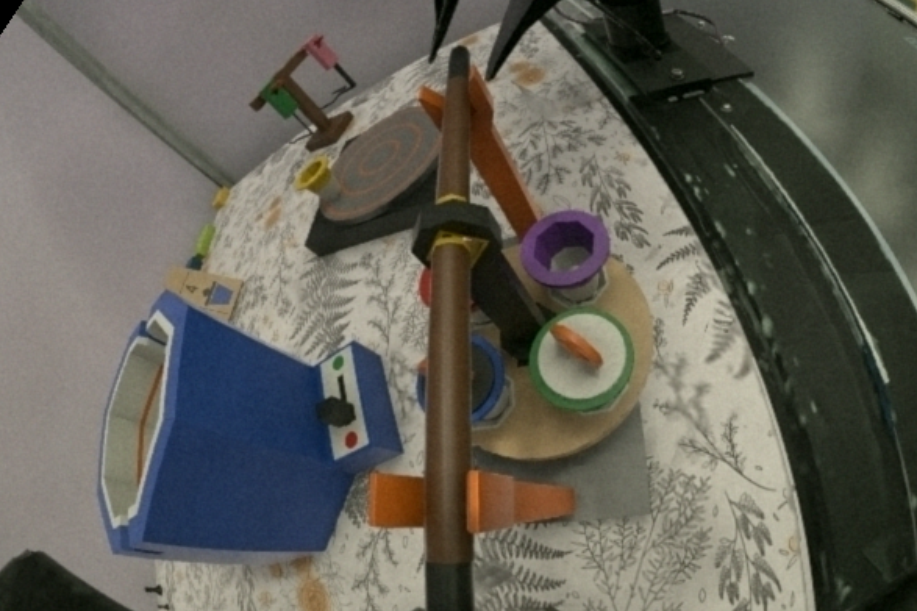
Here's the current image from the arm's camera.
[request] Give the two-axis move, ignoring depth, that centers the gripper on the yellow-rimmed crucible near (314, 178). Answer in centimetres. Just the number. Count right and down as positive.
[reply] (-16.5, -16.3)
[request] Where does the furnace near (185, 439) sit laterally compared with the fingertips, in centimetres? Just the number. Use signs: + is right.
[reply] -15.2
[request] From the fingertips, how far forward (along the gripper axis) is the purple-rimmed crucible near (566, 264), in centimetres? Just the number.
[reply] 14.0
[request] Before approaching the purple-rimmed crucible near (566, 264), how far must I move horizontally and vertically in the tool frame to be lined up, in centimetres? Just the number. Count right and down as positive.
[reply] (4.6, -8.7)
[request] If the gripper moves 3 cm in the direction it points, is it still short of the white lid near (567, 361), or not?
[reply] yes
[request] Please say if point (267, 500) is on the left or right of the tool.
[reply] left
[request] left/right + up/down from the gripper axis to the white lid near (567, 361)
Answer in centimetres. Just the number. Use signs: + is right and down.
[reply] (3.4, -5.3)
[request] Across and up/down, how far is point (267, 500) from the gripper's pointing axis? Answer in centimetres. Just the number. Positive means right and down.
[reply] (-13.5, 5.0)
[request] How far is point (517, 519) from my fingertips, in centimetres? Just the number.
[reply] 2.9
